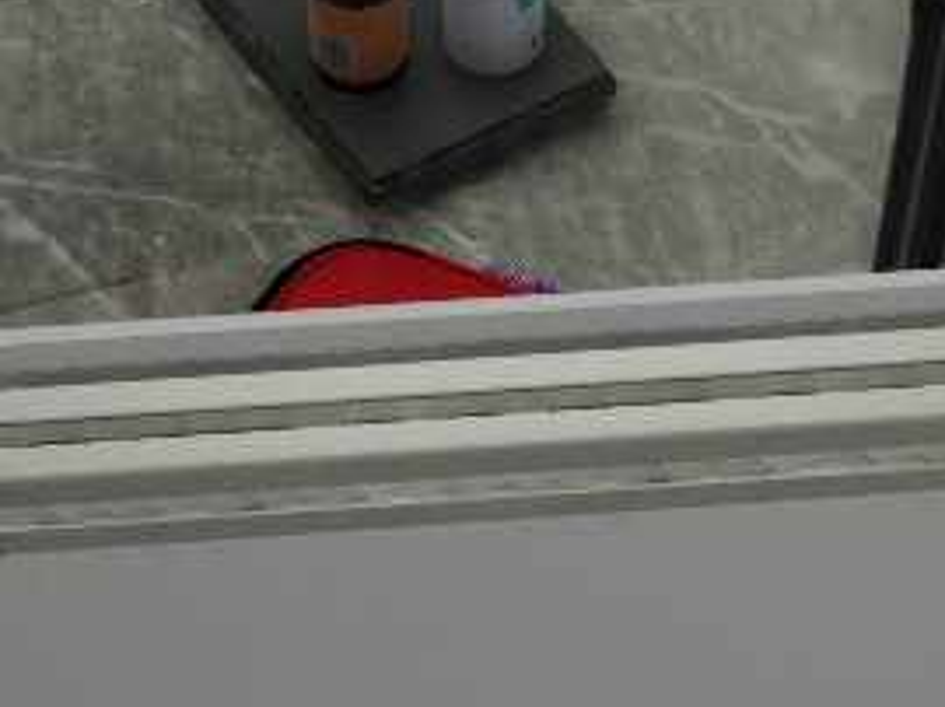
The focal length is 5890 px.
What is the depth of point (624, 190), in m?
2.643
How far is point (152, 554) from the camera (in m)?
1.528
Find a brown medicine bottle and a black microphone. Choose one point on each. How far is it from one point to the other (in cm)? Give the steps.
Brown medicine bottle: pixel (376, 54), depth ≈ 262.6 cm
Black microphone: pixel (932, 113), depth ≈ 262.9 cm
Gap in the image plane ≈ 25.0 cm
Depth gap = 262.9 - 262.6 = 0.3 cm
Total distance = sqrt(gap in the image plane^2 + depth gap^2) = sqrt(25.0^2 + 0.3^2) = 25.0 cm
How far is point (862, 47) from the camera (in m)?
2.705
